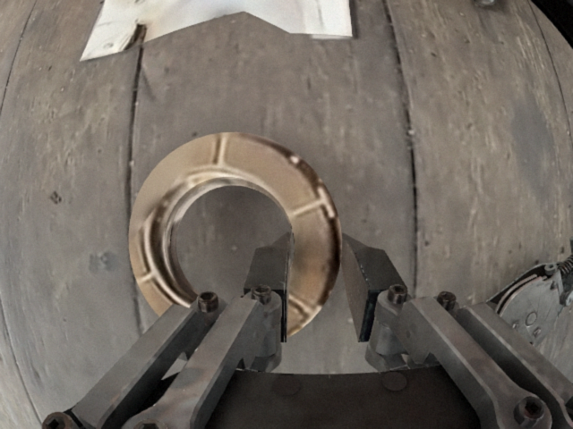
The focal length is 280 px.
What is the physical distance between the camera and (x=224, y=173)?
0.124m

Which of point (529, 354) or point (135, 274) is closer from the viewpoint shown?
point (529, 354)

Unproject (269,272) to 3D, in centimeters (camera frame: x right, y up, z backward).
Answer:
(-0.5, -1.7, -8.4)

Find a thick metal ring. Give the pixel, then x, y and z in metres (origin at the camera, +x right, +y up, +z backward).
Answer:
[155,278], at (-0.064, -0.031, -0.125)

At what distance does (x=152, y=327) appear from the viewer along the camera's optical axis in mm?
46

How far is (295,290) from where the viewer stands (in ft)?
0.403

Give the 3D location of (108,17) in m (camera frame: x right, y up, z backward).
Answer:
(-0.151, 0.168, -0.166)

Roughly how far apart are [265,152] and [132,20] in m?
0.180

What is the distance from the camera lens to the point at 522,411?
2.3cm

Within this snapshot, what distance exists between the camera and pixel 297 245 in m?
0.123

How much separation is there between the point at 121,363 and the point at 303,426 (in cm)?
3.1

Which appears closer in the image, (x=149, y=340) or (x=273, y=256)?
(x=149, y=340)

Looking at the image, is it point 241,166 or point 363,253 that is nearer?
point 363,253

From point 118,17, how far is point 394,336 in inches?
10.81

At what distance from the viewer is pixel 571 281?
0.121 metres

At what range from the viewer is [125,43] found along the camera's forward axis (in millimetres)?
169

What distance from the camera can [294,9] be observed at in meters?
0.165

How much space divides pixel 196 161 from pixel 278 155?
0.038 metres
